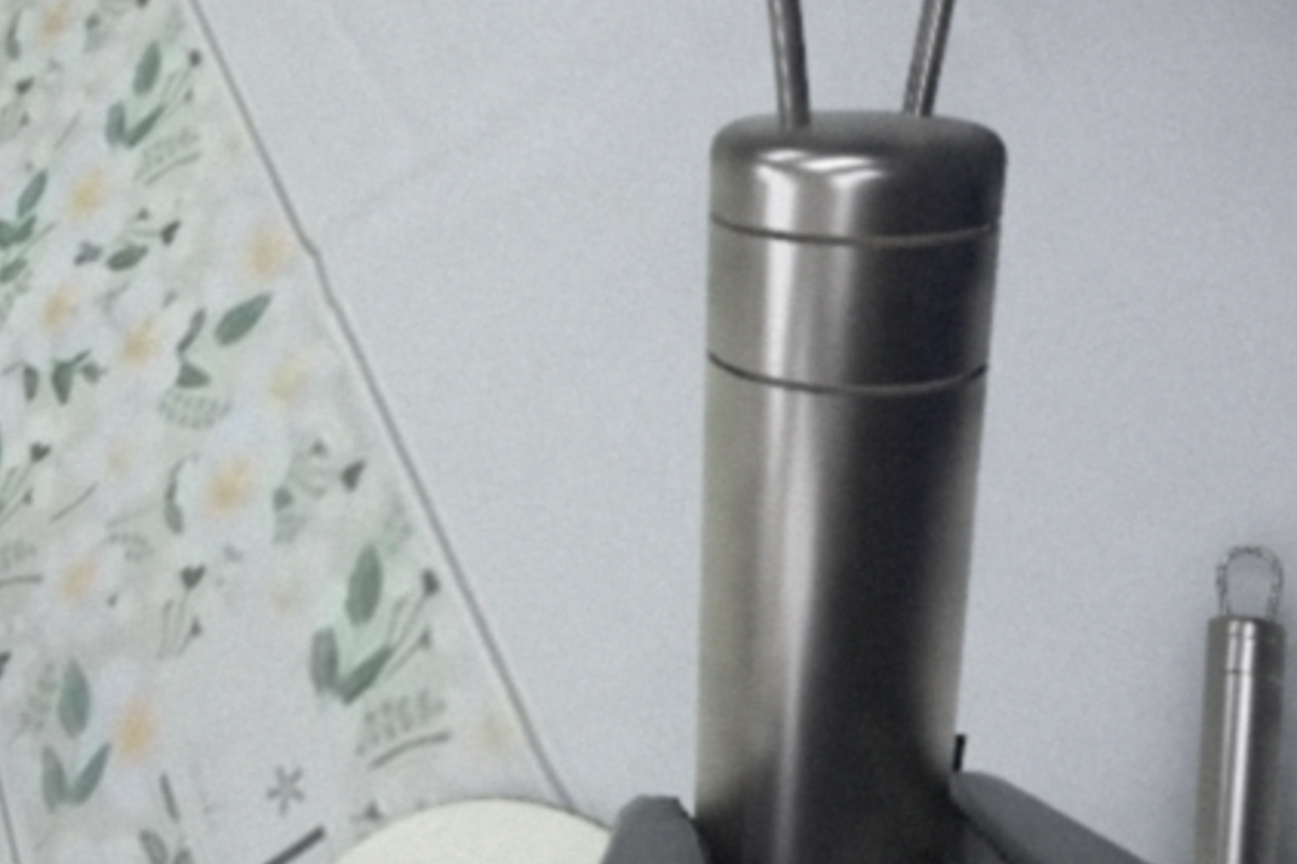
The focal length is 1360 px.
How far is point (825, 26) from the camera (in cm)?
39.2
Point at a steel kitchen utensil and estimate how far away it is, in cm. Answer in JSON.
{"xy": [837, 250], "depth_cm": 6.5}
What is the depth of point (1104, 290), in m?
0.334
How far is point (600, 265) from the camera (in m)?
0.394
